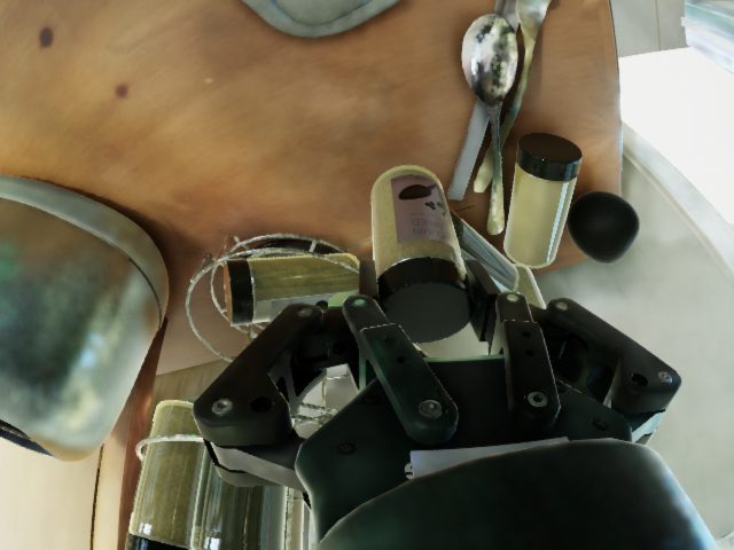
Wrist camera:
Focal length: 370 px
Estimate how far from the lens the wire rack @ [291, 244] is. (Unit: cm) Approximately 28.7 cm.
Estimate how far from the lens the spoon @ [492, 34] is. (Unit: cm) Approximately 17.0 cm.
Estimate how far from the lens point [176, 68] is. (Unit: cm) Approximately 18.3 cm.
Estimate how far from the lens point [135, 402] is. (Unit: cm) Approximately 28.8 cm.
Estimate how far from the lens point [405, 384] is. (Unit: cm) Approximately 8.3 cm.
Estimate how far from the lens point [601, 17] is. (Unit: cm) Approximately 15.9 cm.
